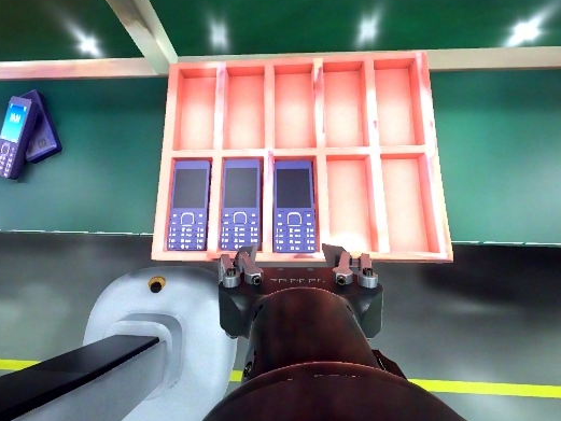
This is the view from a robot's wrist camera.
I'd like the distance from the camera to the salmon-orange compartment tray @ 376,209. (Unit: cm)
It's roughly 28.4cm from the lens.
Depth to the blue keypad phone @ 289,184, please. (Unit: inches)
About 11.4in.
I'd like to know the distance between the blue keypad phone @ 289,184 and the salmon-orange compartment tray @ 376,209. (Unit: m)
I'd say 0.121m.
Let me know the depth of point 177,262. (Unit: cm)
Its depth is about 101.1cm.
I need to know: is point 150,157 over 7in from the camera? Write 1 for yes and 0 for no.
1
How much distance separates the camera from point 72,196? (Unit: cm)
Point 72,196 sits about 31.3cm away.
